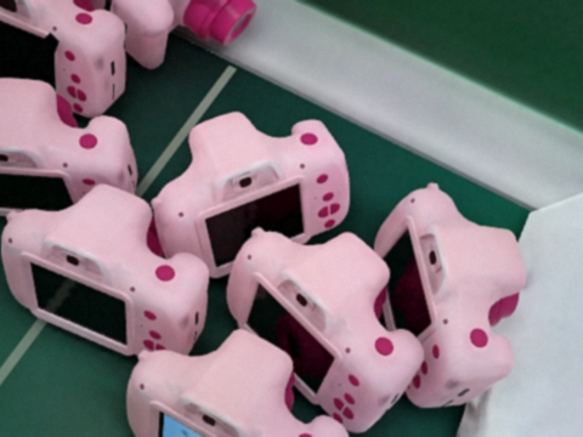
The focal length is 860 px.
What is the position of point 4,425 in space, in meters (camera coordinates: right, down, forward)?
(-0.118, 0.085, 0.352)

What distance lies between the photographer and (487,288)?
32.2 centimetres

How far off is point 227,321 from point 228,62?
0.14 meters

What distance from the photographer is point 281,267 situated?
0.32 meters

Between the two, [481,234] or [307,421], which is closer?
[481,234]

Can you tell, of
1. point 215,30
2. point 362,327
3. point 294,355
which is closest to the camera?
point 362,327

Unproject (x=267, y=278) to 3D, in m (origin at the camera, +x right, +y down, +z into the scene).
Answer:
(-0.009, 0.023, 0.327)

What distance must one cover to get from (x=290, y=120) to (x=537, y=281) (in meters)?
0.14

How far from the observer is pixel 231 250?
366 millimetres

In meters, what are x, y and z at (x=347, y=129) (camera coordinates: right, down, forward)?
(0.028, -0.044, 0.423)

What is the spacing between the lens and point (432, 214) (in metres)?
0.34

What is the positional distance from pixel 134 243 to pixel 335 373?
0.300 feet

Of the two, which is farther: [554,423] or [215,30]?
[215,30]

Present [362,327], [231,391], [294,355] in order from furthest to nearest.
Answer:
[294,355]
[362,327]
[231,391]

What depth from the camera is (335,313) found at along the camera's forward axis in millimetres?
310

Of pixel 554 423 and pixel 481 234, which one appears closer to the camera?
pixel 481 234

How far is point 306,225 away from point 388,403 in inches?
3.50

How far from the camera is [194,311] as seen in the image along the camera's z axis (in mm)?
335

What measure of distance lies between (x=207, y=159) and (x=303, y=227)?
0.192 feet

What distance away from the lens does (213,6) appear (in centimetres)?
41.1

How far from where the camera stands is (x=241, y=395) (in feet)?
0.97

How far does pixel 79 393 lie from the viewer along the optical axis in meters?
0.36

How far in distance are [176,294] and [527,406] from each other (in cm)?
15.4
